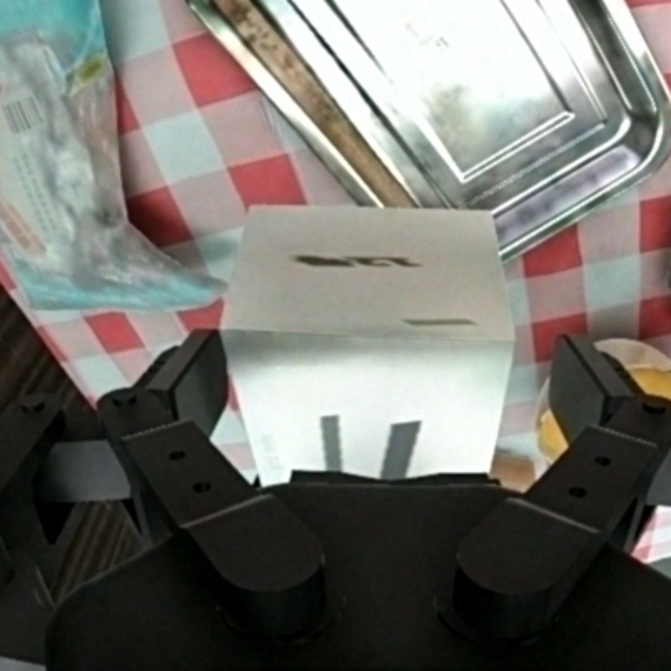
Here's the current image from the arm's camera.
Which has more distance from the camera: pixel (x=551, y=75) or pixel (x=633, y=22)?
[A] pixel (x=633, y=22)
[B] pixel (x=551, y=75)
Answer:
B
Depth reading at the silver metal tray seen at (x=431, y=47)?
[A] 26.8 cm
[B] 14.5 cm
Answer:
A
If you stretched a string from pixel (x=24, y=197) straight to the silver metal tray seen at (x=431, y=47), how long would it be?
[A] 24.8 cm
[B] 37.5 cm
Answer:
A
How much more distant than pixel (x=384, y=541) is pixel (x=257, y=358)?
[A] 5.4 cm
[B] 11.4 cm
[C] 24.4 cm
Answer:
A
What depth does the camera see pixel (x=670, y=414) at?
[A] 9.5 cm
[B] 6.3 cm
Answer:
A
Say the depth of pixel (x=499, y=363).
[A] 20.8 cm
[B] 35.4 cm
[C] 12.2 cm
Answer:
C
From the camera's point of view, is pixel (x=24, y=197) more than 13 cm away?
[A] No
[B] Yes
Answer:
B
